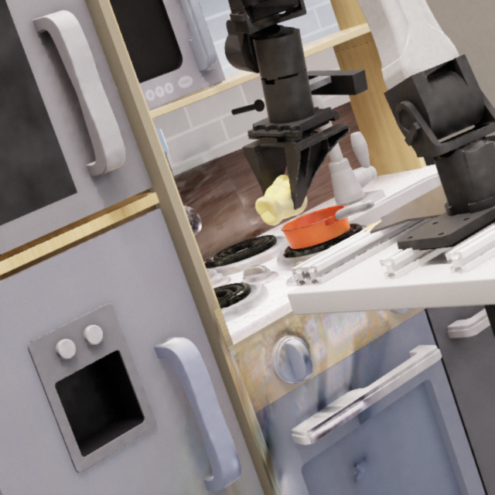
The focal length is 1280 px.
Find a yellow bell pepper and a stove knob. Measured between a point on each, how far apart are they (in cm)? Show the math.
Yellow bell pepper: at (267, 207), depth ≈ 153.5 cm
Stove knob: at (263, 271), depth ≈ 158.2 cm
Offset in the image plane ≈ 7.7 cm
Depth offset = 158.2 - 153.5 = 4.7 cm
Total distance = √(offset in the image plane² + depth offset²) = √(7.7² + 4.7²) = 9.0 cm
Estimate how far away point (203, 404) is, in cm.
131.8
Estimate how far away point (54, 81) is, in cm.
128.3
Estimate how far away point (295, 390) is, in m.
1.437
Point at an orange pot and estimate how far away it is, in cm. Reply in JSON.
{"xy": [335, 223], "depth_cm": 159.6}
